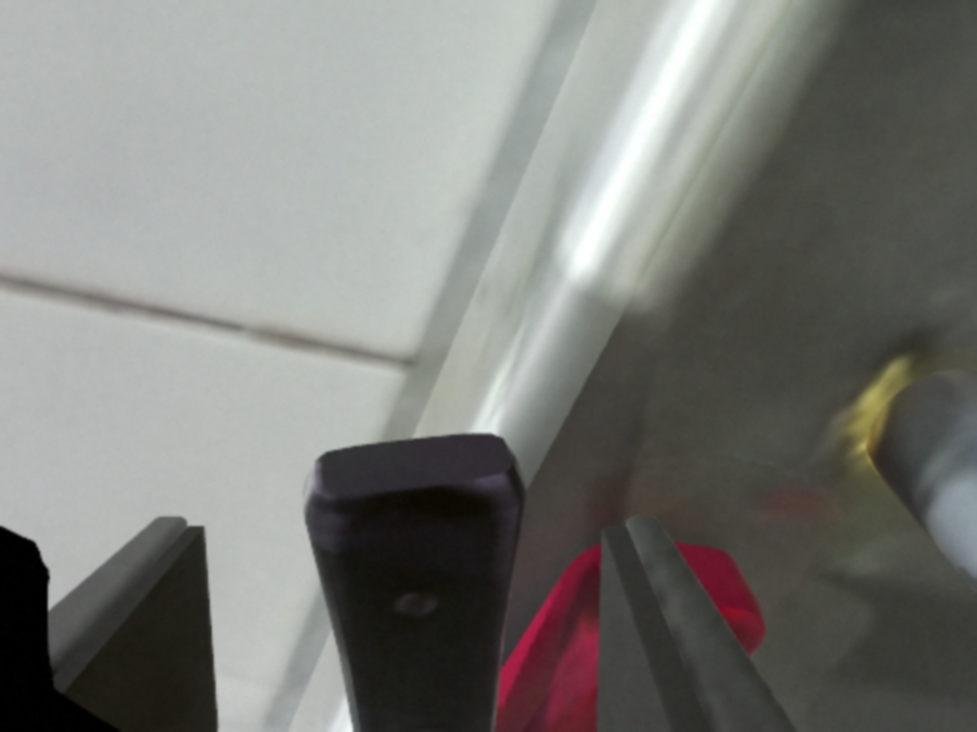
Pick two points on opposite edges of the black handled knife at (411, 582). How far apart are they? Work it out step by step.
Real size ≈ 2.7 cm
Edge pixels: (320, 582), (513, 582)
Apparent size = 513 − 320 = 193 px
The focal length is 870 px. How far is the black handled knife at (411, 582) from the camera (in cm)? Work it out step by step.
Distance = focal length × real size / apparent size = 870 × 2.7 / 193 = 12.2 cm
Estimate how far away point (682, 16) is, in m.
0.121
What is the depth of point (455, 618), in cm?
12.5
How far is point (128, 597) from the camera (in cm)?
8.8
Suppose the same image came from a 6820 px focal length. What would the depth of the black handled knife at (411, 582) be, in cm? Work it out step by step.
Distance = focal length × real size / apparent size = 6820 × 2.7 / 193 = 95.4 cm
